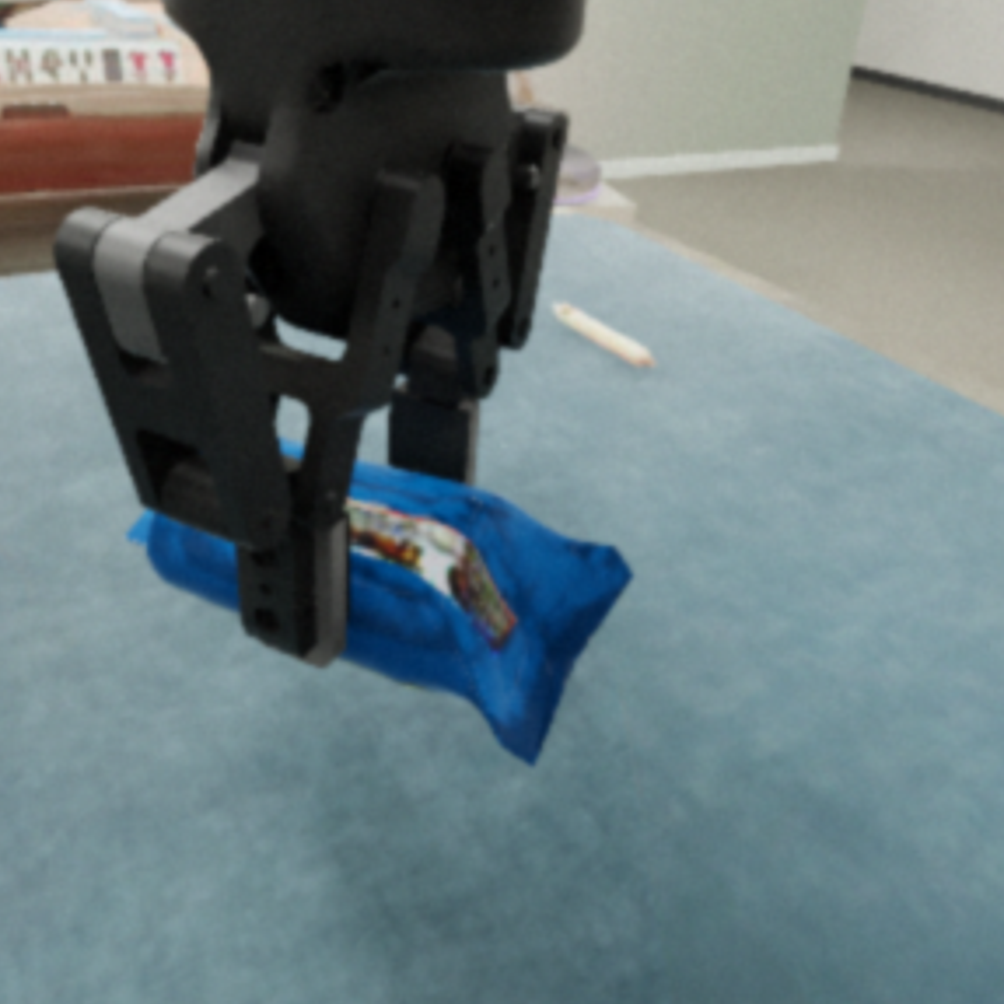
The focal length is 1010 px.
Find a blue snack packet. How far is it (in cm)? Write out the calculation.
Location: (498, 627)
Edges: (405, 687), (506, 496)
Apparent size = √((506 - 405)² + (687 - 496)²) = 216 px
True size ≈ 4.7 cm
Depth = focal length · true size / apparent size = 1010 · 4.7 / 216 = 22.0 cm
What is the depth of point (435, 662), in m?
0.209
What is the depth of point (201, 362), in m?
0.147
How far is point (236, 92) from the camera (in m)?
0.159
